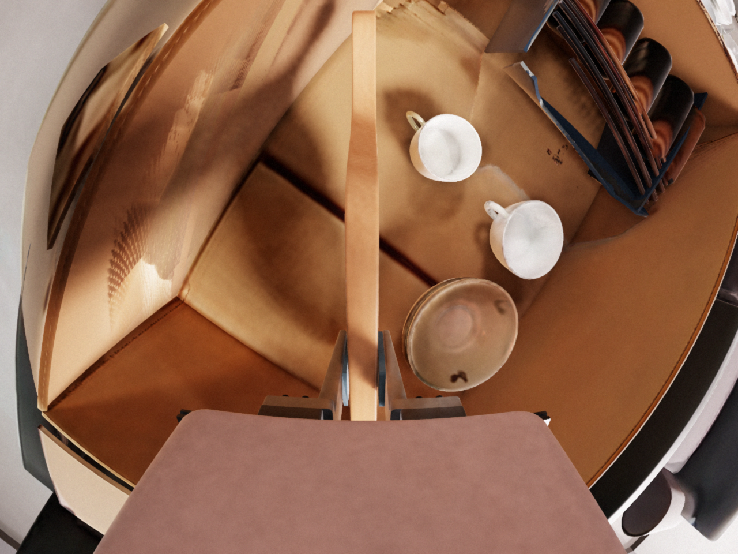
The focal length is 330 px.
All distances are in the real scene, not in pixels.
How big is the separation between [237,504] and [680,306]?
366mm

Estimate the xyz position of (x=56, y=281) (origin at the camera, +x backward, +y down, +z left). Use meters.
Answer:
(-0.099, 0.002, 0.142)

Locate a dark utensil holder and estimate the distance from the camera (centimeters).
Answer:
(644, 118), 23.4 centimeters

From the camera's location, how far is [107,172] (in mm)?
101

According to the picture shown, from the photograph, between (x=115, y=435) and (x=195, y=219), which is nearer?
(x=115, y=435)

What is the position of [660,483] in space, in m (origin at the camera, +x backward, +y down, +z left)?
(-0.639, 0.721, -1.019)

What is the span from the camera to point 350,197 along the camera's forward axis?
0.140m

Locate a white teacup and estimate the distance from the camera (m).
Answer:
(526,235), 0.384 m

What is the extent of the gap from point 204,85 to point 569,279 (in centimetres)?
43.4

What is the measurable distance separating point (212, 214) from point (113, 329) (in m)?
0.157

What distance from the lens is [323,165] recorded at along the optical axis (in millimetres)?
333

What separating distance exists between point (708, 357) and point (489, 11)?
26.50 inches

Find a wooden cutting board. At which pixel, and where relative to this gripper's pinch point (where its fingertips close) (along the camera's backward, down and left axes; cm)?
(359,277), offset (4.7, -4.1, 0.2)

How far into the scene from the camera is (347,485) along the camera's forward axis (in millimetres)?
73

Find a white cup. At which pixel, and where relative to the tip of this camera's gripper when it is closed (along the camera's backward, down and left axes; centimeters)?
(454, 154), offset (-15.6, -18.1, -10.1)

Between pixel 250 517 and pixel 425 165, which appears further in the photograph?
pixel 425 165

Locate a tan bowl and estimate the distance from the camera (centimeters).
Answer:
[445, 351], 36.7 centimeters

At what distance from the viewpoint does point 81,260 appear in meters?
0.112

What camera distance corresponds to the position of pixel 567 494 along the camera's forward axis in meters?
0.062

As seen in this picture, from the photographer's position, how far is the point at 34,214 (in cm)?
14.1

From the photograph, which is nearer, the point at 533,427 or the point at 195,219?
the point at 533,427

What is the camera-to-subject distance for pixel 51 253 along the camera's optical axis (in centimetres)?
10.6
